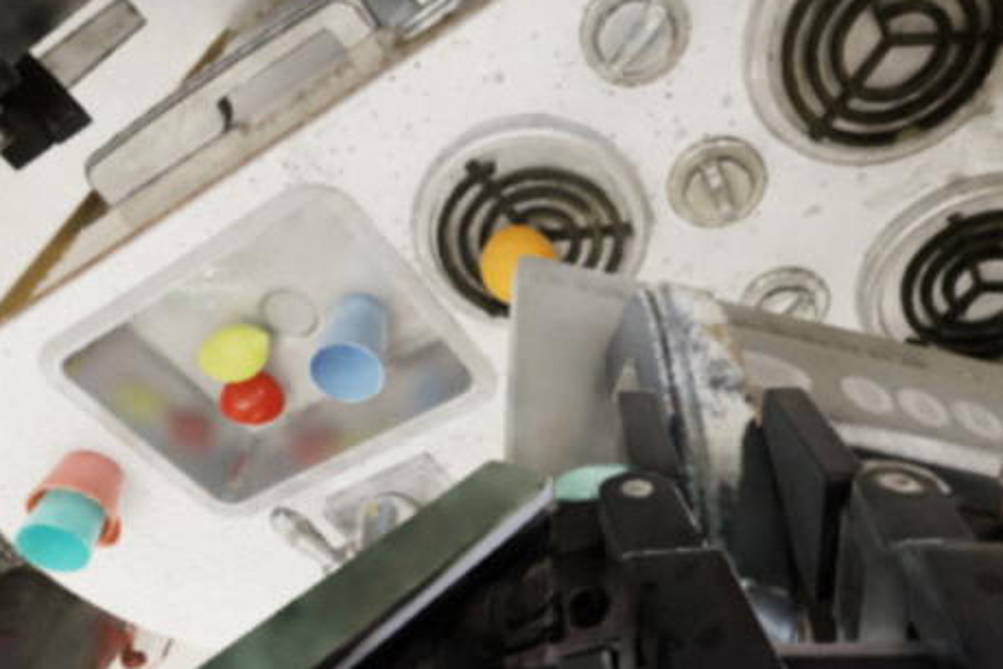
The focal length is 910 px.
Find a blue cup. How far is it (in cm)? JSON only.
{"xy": [359, 326], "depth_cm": 58.6}
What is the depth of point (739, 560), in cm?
13.8
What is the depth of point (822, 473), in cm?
13.1
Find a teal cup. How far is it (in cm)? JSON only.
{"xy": [60, 534], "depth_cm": 62.0}
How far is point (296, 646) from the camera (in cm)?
8.6
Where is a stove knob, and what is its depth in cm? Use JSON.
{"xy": [641, 31], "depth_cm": 42.3}
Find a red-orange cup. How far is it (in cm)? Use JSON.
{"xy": [75, 466], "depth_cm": 61.1}
